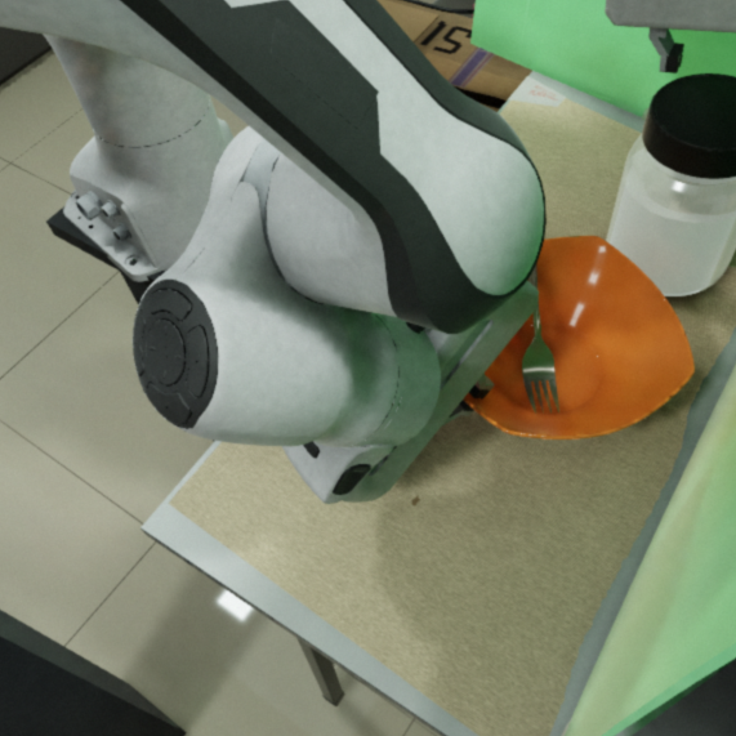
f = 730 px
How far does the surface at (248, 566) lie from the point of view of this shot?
57.4 cm
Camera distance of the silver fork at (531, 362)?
62.2 cm
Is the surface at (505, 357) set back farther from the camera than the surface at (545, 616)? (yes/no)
yes
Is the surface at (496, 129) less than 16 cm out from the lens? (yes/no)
no
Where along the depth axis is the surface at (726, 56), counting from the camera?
74.3 cm
